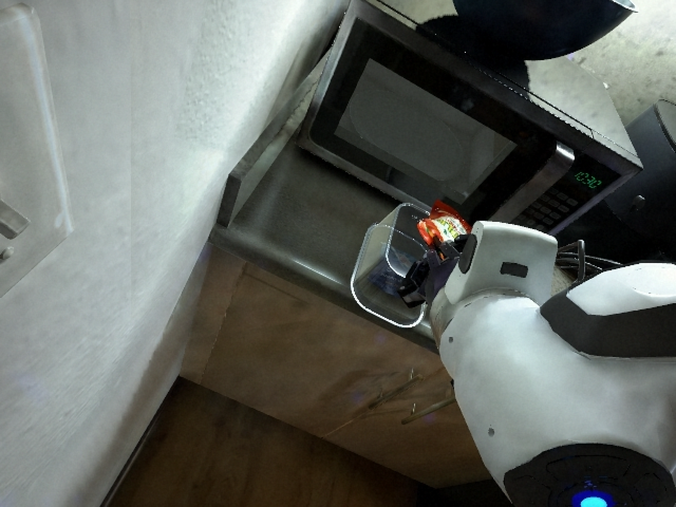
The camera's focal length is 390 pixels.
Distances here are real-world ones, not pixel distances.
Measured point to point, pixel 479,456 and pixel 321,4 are 101 centimeters apart.
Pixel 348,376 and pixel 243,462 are 58 centimeters apart.
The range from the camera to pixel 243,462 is 117 centimeters.
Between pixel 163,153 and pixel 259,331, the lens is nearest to pixel 163,153.
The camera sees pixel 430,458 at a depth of 105 centimeters.
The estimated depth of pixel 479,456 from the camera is 95 centimeters.
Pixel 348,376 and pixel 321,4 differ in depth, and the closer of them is pixel 321,4.
